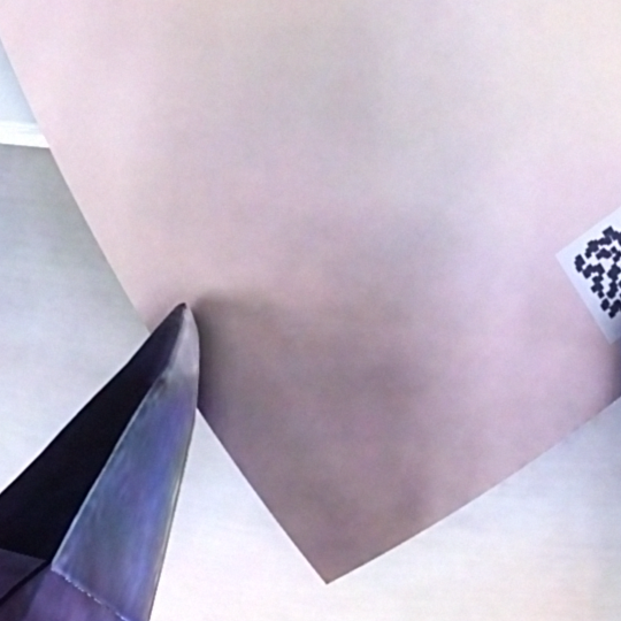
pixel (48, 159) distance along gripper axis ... 91 mm.
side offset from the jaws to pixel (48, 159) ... 124 mm to the left.
